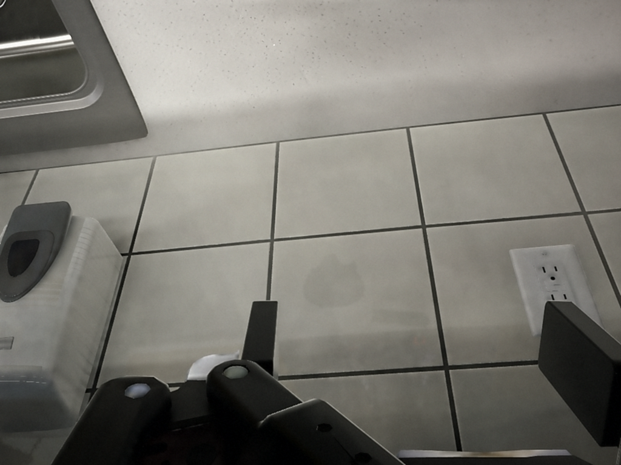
Query: Does point (x=10, y=105) lie farther from the camera than point (x=562, y=215)? Answer yes or no.
Result: yes
Query: Does point (x=574, y=359) lie farther from the camera than point (x=191, y=23)? Answer yes or no.
Result: no
Query: Does point (x=567, y=307) lie farther from the camera than the dispenser at (x=36, y=223)? Answer yes or no.
Result: no
Query: Does point (x=546, y=100) lie farther from the camera than point (x=57, y=243)? Answer yes or no.
Result: yes
Query: How far do you reckon the dispenser at (x=36, y=223) is from point (x=574, y=359) (centimetres)? Reply in plain English.
Result: The distance is about 69.1 centimeters.
